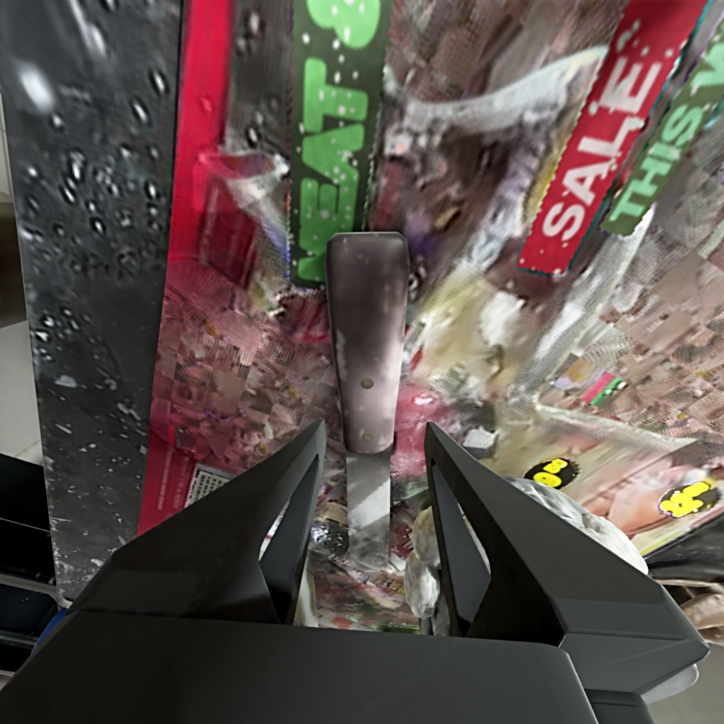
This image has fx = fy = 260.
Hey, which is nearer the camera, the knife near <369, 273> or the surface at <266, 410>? The knife near <369, 273> is the nearer one.
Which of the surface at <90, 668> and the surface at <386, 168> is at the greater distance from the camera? Farther: the surface at <386, 168>
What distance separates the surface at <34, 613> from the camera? Close to 46.8cm.
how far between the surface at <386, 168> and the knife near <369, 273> Just about 3.1cm.
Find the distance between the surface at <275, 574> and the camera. Its depth is about 8.2cm.
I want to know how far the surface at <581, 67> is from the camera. Looks like 6.5cm.
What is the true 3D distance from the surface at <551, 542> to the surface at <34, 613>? About 85.0cm, straight-line.
